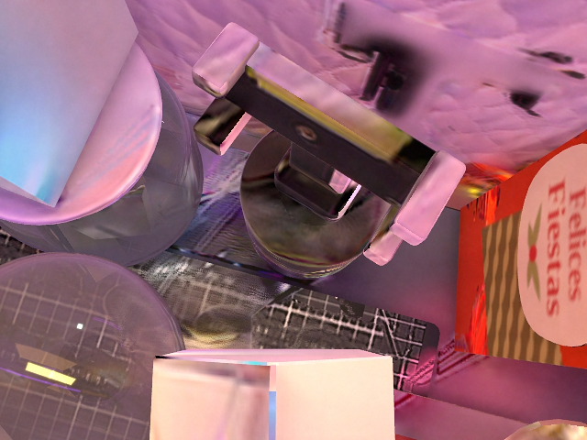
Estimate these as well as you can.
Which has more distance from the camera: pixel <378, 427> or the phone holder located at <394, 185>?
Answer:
the phone holder located at <394, 185>
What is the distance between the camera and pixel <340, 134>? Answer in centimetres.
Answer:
16.7 cm
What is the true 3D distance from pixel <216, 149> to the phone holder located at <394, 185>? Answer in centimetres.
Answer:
6.2 cm
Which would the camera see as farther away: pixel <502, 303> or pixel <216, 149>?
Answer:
pixel <502, 303>
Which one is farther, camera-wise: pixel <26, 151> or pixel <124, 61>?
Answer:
pixel <124, 61>
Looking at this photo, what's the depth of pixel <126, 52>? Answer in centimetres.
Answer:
23.0 cm
